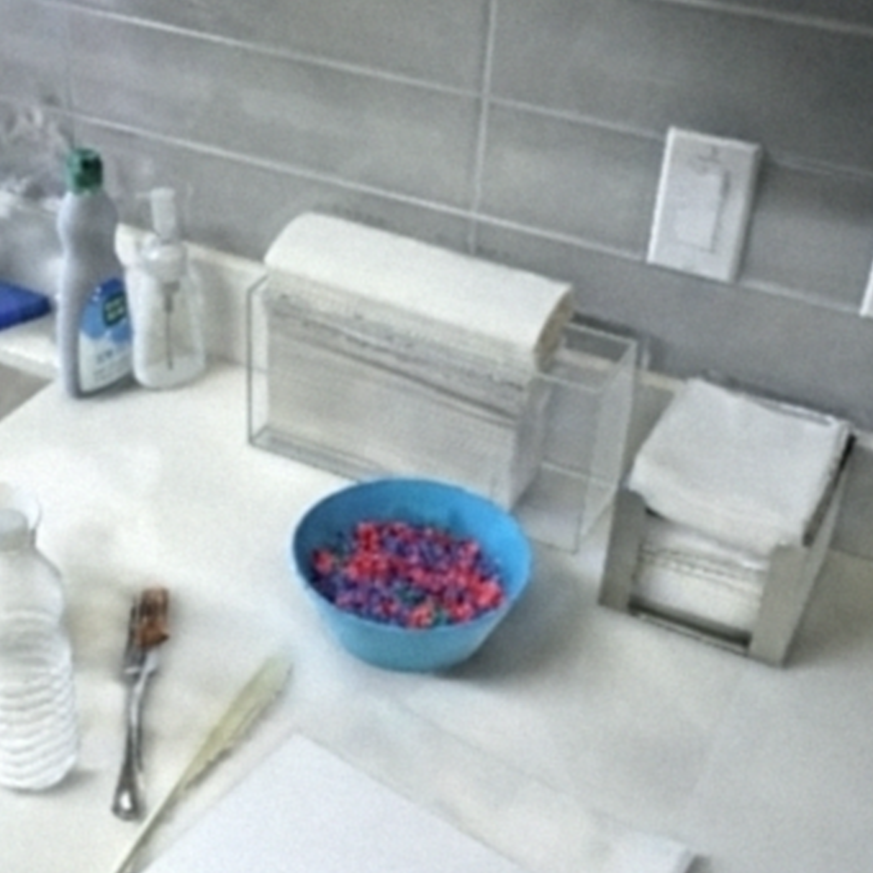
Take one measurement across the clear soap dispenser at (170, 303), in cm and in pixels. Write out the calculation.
Actual size ≈ 18.6 cm
Edge pixels: (170, 190), (170, 387)
Size in pixels = 387 − 190 = 197 px
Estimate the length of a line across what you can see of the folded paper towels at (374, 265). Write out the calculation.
Actual size ≈ 23.6 cm
Edge pixels: (277, 238), (551, 316)
Size in pixels = √((551 − 277)² + (316 − 238)²) = 285 px
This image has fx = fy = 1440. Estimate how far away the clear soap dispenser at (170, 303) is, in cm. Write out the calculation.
Distance = focal length × actual size / size in pixels = 1440 × 18.6 / 197 = 136.0 cm
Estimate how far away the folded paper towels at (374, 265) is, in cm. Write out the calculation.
Distance = focal length × actual size / size in pixels = 1440 × 23.6 / 285 = 119.2 cm
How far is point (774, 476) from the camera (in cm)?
103.1
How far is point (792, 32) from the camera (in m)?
1.003
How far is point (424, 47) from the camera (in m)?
1.139
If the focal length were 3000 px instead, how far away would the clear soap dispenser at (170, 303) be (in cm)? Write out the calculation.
Distance = focal length × actual size / size in pixels = 3000 × 18.6 / 197 = 283.2 cm
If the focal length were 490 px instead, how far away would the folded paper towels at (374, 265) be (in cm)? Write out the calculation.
Distance = focal length × actual size / size in pixels = 490 × 23.6 / 285 = 40.6 cm
